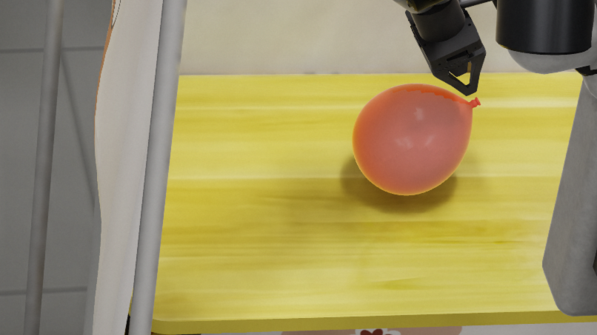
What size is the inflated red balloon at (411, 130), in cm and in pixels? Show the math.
Actual span ≈ 13.8 cm
Edges: (394, 194), (425, 83)
Span in the image = √((425 - 394)² + (194 - 83)²) = 115 px
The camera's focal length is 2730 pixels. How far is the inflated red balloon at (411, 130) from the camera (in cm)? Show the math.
Distance from the camera = focal length · actual span / span in the image = 2730 · 13.8 / 115 = 327.6 cm
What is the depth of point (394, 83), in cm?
347.2
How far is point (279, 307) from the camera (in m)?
3.110
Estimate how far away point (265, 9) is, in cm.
338.1
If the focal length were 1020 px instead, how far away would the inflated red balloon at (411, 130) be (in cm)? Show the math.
Distance from the camera = focal length · actual span / span in the image = 1020 · 13.8 / 115 = 122.4 cm
